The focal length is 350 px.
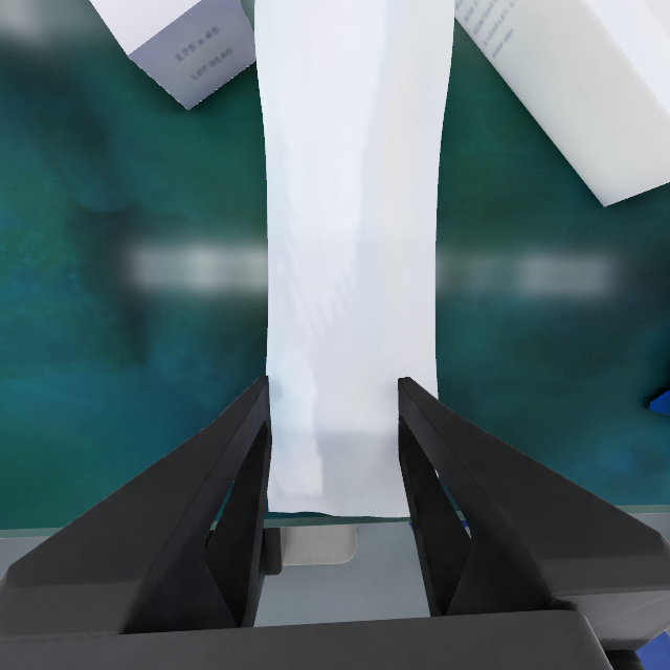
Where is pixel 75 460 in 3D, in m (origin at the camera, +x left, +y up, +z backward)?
(0.132, -0.064, -0.178)

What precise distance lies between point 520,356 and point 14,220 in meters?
0.250

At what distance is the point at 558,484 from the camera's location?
0.055 metres

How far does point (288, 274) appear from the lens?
10.3 centimetres

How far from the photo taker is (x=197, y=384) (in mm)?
173

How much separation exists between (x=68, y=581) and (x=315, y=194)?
0.091m

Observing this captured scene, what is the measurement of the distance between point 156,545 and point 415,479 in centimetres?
7.0

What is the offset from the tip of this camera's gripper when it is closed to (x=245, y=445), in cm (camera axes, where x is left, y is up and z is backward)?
(2.0, -0.9, 3.5)

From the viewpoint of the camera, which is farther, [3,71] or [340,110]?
[3,71]

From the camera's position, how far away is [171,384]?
0.173 metres

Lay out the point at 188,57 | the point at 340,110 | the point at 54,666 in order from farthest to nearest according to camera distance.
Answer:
1. the point at 188,57
2. the point at 340,110
3. the point at 54,666

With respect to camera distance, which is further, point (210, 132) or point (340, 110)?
point (210, 132)

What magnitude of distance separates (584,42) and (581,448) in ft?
0.581

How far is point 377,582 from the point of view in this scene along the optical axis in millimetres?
1013

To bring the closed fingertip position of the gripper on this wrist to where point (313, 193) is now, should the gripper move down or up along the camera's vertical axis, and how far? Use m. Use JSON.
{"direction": "up", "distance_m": 0.057}

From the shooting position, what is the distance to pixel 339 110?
0.091 metres

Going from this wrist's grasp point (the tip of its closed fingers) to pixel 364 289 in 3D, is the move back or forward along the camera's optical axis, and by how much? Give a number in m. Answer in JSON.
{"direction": "back", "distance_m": 0.019}

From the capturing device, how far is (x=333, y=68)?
90 millimetres

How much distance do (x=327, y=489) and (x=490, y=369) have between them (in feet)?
0.349

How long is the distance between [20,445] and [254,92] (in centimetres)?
20.6

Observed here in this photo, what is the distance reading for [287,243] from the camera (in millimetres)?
103

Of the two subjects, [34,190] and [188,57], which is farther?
[34,190]

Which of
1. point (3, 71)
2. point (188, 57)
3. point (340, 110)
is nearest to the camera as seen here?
point (340, 110)

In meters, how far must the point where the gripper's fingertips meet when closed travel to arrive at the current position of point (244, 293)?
0.076

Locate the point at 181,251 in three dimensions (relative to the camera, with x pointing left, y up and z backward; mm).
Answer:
(73, 39, -165)

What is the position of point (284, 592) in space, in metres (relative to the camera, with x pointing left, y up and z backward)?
(0.148, -0.747, -1.013)

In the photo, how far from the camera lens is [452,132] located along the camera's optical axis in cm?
16.0
